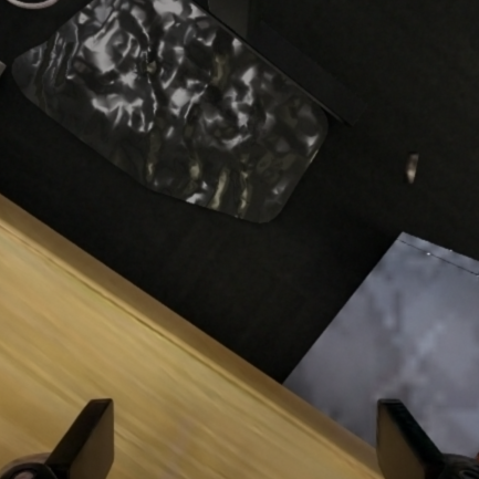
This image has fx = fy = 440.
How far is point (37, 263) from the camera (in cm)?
19.3
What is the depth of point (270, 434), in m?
0.205
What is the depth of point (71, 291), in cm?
19.4
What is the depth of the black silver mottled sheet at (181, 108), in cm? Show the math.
Actual size: about 54.4 cm
Edges: (69, 19), (290, 194)
Apparent size = sqrt((290 - 69)^2 + (194 - 19)^2) = 282 px
Distance = focal length * actual size / apparent size = 440 * 54.4 / 282 = 84.9 cm
